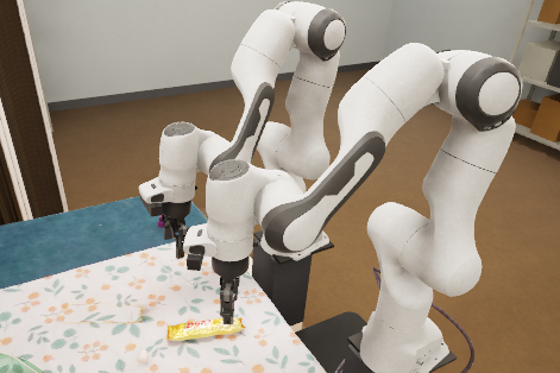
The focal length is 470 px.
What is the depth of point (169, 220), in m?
1.19
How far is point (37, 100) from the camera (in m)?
2.14
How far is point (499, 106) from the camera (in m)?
0.74
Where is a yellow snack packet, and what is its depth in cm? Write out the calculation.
Position in the image: (216, 323)
Endpoints: (167, 333), (242, 323)
Size in pixels = sqrt((242 - 167)^2 + (333 - 323)^2) = 76 px
True size: about 18.6 cm
Depth = focal length * true size / size in pixels = 470 * 18.6 / 76 = 115.0 cm
